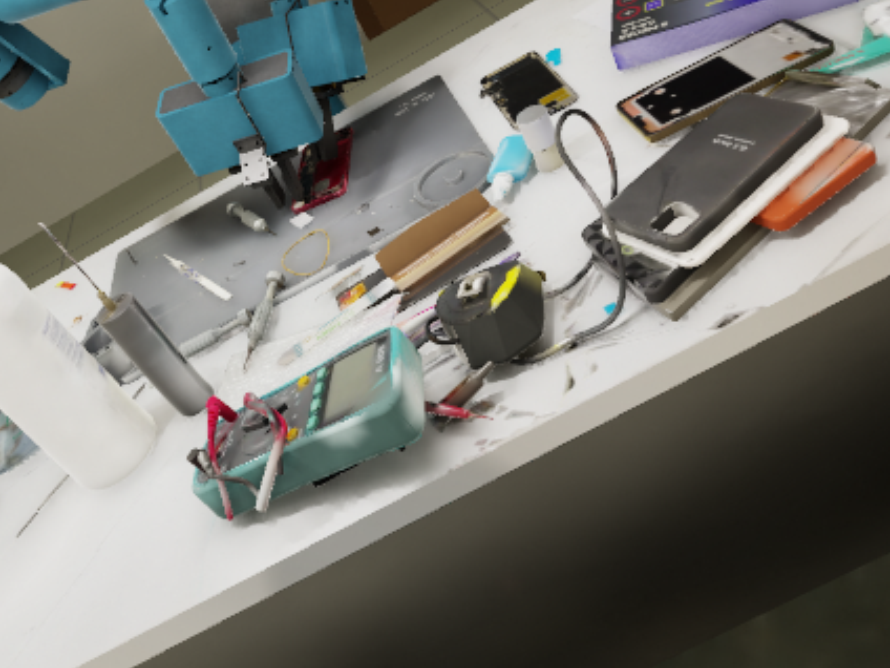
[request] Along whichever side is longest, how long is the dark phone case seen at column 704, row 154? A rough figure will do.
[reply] 15 centimeters
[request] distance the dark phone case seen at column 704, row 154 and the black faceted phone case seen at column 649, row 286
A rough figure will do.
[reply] 12 centimeters
